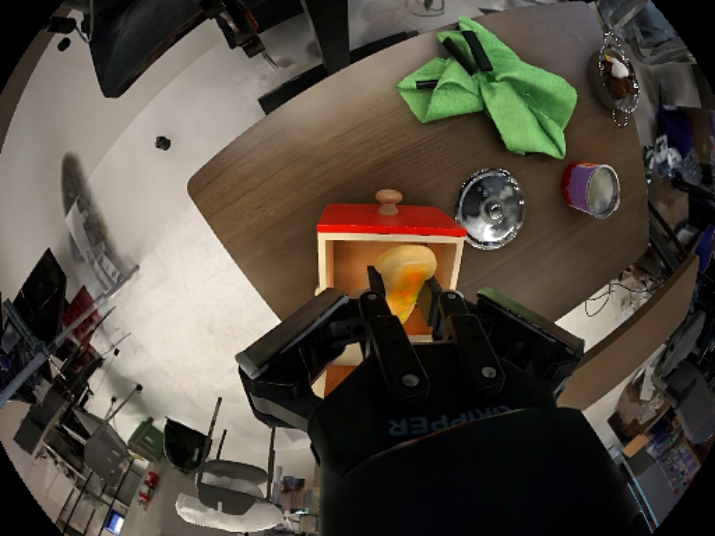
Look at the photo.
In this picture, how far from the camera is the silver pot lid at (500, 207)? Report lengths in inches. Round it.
The silver pot lid at (500, 207) sits about 11 inches away.
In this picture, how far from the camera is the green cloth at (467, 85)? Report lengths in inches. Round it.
The green cloth at (467, 85) sits about 8 inches away.
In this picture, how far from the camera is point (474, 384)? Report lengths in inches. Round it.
Point (474, 384) sits about 3 inches away.
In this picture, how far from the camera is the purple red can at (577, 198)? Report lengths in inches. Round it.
The purple red can at (577, 198) sits about 10 inches away.
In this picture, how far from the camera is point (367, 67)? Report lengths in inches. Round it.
Point (367, 67) sits about 9 inches away.
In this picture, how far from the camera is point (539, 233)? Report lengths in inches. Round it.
Point (539, 233) sits about 12 inches away.
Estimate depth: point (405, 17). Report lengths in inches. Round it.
The depth is 27 inches.
